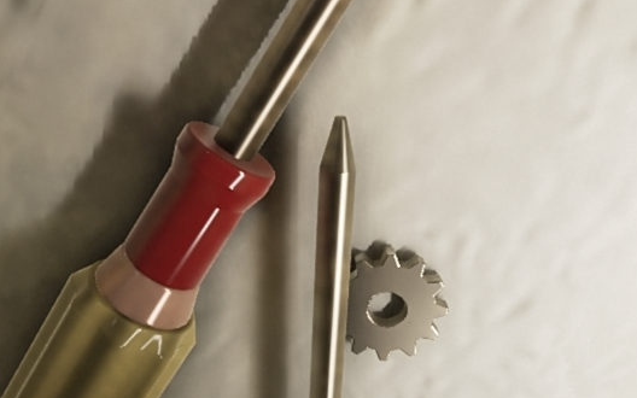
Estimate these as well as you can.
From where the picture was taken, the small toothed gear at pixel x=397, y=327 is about 73 millimetres away.
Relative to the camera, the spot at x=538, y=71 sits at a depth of 66 millimetres.
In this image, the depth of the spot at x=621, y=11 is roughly 64 millimetres.
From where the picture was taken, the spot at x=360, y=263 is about 70 millimetres away.
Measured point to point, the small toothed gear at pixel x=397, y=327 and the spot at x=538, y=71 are 31 millimetres apart.
